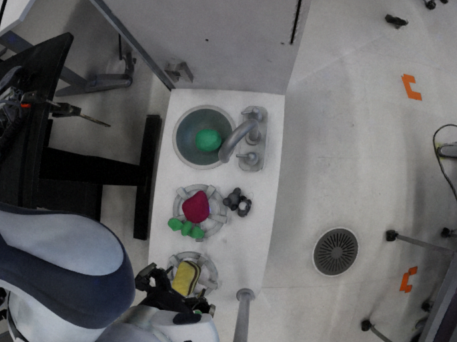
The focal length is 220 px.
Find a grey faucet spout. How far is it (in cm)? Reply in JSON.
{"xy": [239, 135], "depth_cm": 35.6}
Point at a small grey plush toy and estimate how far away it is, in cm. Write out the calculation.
Location: (235, 202)
Opposite edges: (229, 194), (248, 212)
Apparent size = √((248 - 229)² + (212 - 194)²) = 26 px
Actual size ≈ 5.9 cm
Distance = focal length · actual size / apparent size = 220 · 5.9 / 26 = 49.9 cm
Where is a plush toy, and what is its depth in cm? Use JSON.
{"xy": [196, 204], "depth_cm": 45.7}
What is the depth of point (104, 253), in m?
0.126
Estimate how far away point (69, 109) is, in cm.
37.8
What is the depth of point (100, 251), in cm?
12.5
